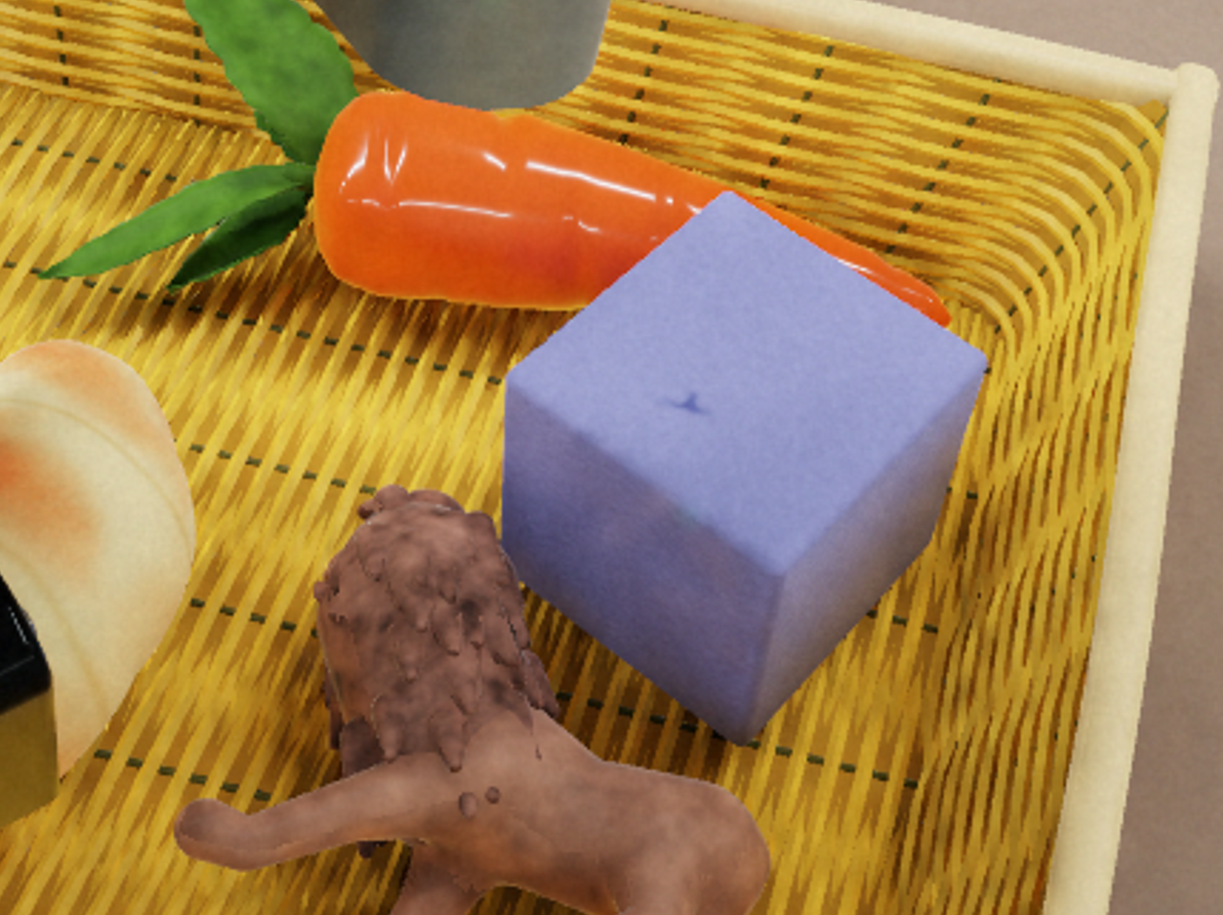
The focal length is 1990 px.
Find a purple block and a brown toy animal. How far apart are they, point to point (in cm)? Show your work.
Purple block: pixel (836, 428), depth ≈ 33.7 cm
Brown toy animal: pixel (400, 582), depth ≈ 33.4 cm
Gap across the image ≈ 7.8 cm
Depth gap = 33.7 - 33.4 = 0.3 cm
Straight-line distance = √(gap across the image² + depth gap²) = √(7.8² + 0.3²) = 7.8 cm
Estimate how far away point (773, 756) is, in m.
0.365
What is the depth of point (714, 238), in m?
0.363
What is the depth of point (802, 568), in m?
0.325
